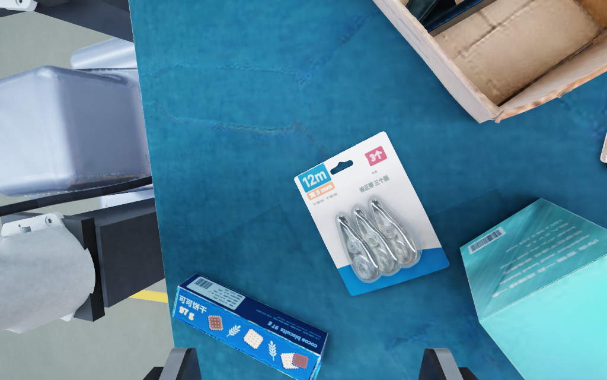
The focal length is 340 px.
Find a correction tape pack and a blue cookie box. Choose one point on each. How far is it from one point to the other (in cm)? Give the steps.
Correction tape pack: pixel (352, 222), depth ~ 39.1 cm
Blue cookie box: pixel (283, 344), depth ~ 41.1 cm
Gap across the image ~ 16.7 cm
Depth gap = 41.1 - 39.1 = 2.0 cm
Total distance = sqrt(gap across the image**2 + depth gap**2) = sqrt(16.7**2 + 2.0**2) = 16.8 cm
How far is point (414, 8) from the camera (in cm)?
31.9
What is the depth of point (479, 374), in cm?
37.9
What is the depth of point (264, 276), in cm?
45.9
